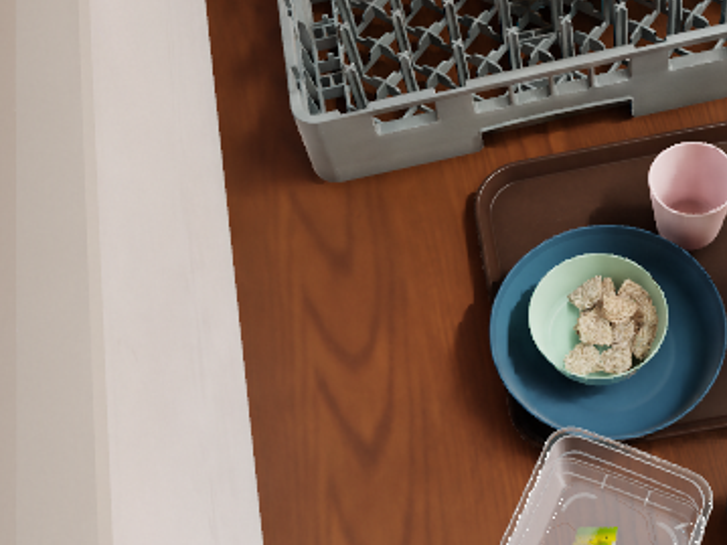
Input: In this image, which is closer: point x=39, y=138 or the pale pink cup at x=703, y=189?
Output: point x=39, y=138
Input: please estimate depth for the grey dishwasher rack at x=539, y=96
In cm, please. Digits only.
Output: 109.6
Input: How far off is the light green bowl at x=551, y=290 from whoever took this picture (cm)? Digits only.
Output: 102.9
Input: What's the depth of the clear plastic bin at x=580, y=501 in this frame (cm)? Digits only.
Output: 96.7
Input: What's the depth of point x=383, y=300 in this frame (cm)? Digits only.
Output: 110.0
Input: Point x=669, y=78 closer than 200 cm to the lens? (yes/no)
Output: Yes.
